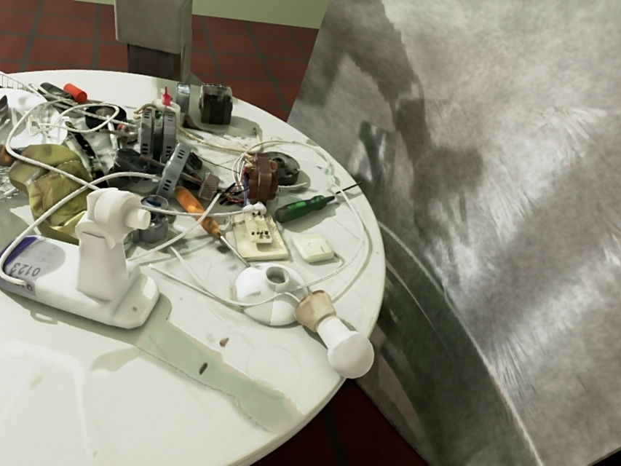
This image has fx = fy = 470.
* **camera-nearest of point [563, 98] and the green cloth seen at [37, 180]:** green cloth seen at [37, 180]
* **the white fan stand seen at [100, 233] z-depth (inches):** 21
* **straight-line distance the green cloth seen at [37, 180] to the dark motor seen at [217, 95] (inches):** 16
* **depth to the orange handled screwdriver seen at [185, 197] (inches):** 31
